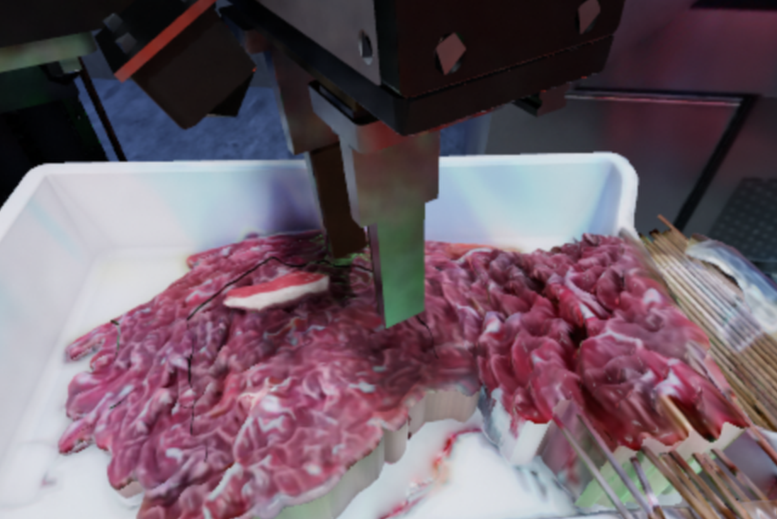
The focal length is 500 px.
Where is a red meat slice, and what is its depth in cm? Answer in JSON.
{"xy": [317, 283], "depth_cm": 28.0}
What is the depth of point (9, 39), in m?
0.306
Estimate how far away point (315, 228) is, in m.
0.350
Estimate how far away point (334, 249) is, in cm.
19.9
